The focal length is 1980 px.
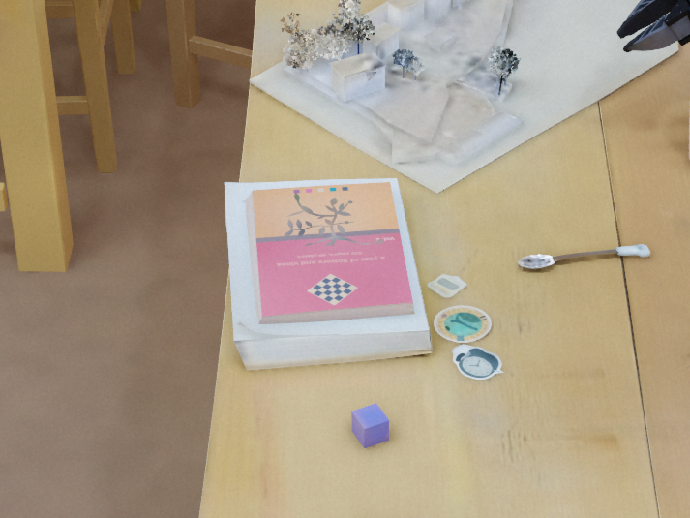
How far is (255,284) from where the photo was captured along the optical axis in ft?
7.087

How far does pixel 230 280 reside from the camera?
2.176 m

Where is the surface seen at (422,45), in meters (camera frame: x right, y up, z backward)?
(0.102, 0.279, -2.593)

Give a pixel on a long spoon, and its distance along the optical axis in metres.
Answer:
(639, 249), 2.252 metres

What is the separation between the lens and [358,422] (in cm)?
200.1

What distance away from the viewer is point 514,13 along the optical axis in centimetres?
267.9

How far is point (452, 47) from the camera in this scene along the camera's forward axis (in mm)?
2588

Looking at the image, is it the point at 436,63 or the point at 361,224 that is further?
the point at 436,63

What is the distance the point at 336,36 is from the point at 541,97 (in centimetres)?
27.6

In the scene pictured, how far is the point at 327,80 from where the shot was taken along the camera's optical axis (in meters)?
2.529

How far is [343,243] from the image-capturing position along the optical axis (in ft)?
7.206

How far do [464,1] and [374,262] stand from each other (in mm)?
638

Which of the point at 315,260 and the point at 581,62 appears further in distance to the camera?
the point at 581,62

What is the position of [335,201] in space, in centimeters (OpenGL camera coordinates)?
(-1.1, 6.5, -225.8)

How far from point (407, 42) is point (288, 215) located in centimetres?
45.7

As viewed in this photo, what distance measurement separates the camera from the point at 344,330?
82.79 inches

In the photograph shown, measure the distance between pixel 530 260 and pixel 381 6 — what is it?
0.591 meters

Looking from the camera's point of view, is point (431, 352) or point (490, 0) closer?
point (431, 352)
